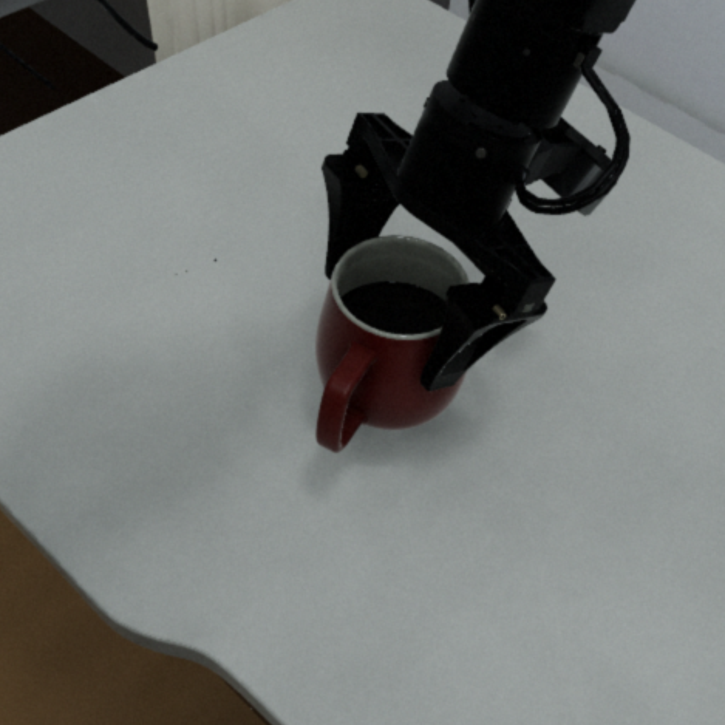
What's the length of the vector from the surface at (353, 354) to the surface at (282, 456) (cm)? 11.6
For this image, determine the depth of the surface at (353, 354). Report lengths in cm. 47.8
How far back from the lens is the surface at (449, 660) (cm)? 48.6
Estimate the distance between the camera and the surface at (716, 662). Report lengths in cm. 49.2
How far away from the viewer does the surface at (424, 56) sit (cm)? 84.8
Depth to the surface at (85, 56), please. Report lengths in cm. 209.1
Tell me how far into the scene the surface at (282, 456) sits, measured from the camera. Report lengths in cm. 56.5
